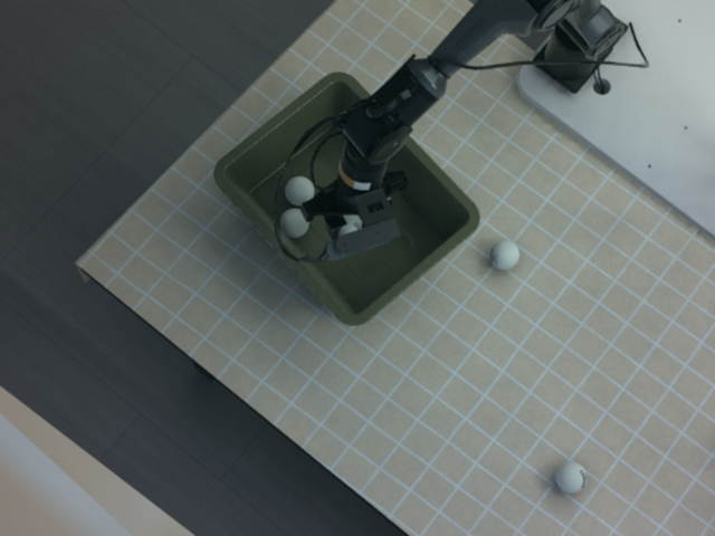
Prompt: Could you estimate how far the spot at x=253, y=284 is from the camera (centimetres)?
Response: 198 cm

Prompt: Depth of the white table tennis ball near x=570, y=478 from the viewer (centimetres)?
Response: 187 cm

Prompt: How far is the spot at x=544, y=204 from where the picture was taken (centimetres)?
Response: 202 cm

